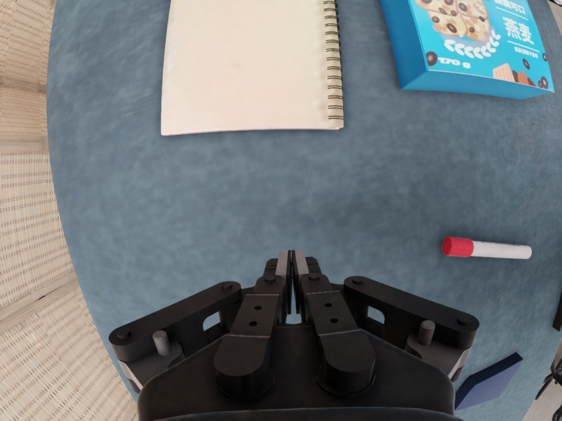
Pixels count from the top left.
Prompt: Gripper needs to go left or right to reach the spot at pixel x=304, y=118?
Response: right

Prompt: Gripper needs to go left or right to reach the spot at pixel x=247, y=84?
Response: left

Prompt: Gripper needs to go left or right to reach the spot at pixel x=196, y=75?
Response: left

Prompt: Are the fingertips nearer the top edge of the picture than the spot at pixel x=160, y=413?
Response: yes

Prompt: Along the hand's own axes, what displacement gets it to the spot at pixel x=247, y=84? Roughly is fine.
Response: left by 4cm / up by 12cm / forward by 7cm

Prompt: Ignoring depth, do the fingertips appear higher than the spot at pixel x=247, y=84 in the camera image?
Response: no

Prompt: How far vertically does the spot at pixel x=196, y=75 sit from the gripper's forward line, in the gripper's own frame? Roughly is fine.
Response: up by 14cm

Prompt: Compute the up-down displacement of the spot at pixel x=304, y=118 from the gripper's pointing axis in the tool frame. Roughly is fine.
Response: up by 9cm

